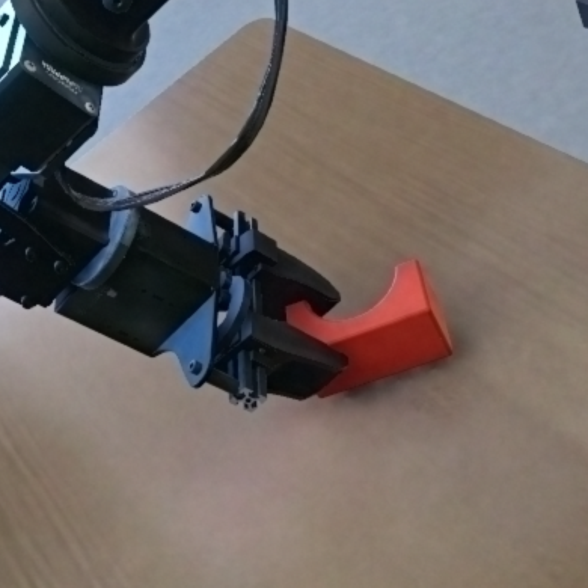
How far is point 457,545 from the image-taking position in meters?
0.400

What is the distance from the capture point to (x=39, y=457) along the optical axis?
516 mm

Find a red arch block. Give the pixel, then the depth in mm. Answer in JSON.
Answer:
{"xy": [376, 339], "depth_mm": 439}

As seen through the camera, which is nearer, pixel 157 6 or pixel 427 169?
pixel 157 6

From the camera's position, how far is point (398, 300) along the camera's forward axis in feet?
1.440

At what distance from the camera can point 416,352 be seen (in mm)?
446

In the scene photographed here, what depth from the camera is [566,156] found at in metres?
0.505

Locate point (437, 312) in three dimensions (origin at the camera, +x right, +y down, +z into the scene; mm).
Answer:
(57, 7, 448)

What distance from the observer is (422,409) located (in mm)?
445

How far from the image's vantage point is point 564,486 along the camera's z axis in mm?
398

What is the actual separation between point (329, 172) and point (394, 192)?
0.146ft

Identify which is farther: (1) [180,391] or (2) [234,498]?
(1) [180,391]

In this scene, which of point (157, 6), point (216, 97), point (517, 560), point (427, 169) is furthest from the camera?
point (216, 97)

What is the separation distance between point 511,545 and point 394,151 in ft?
0.754

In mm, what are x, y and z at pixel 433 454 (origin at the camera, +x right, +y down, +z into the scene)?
(53, 61, 429)

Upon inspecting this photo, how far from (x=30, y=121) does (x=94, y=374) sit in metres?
0.231

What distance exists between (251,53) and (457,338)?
0.284 m

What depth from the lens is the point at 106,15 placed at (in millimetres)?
329
